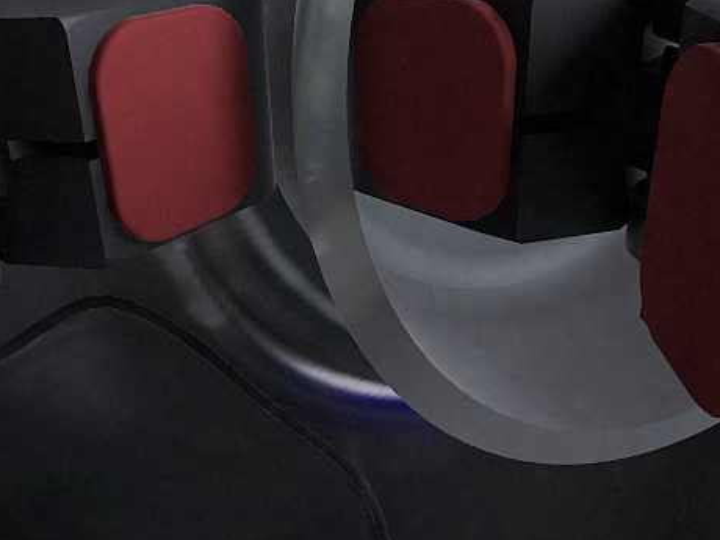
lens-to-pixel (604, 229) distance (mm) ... 128
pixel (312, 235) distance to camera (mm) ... 133
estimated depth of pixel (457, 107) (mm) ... 120
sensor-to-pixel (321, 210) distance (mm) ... 131
